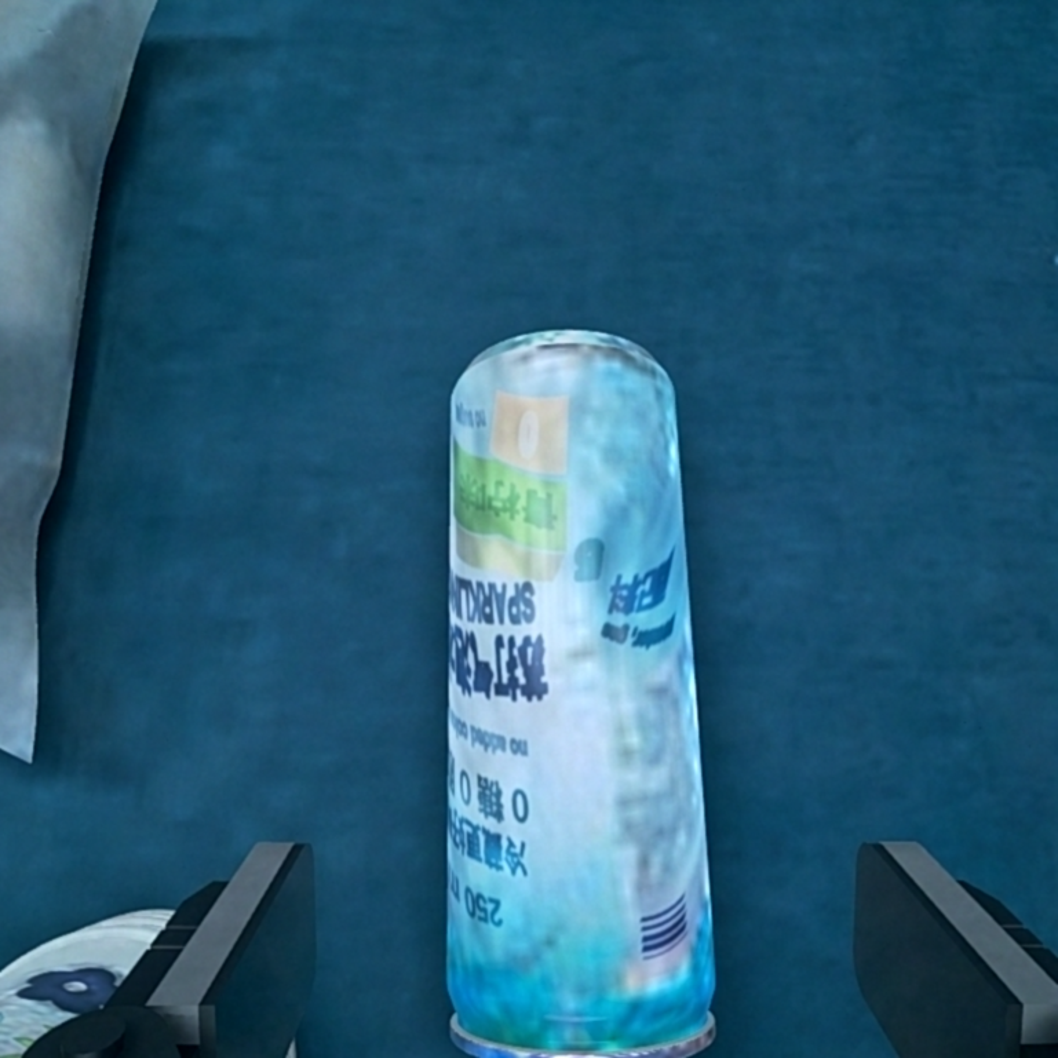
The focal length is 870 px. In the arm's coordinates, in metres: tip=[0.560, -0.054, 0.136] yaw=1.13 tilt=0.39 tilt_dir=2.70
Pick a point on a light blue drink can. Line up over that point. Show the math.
Light blue drink can: pixel (580, 635)
Spot straight below the gripper: (571, 871)
Gap right in the picture ≈ 0.003 m
Gap up in the picture ≈ 0.043 m
Picture right, in the arm's axes = (cos(yaw), sin(yaw)) = (cos(1.13), sin(1.13)) = (0.427, 0.904)
Picture up, in the arm's axes = (-sin(yaw), cos(yaw)) = (-0.904, 0.427)
Move = gap right × picture right + gap up × picture up = 0.003 × (0.427, 0.904) + 0.043 × (-0.904, 0.427) = (-0.038, 0.021) m
Goal = tip + move = (0.560, -0.054) + (-0.038, 0.021) = (0.522, -0.033) m
Distance to move = √((-0.038)² + 0.021²) = 0.043 m
Lined up to begin with (within 0.02 m)? 0.043 ≥ 0.02, so no
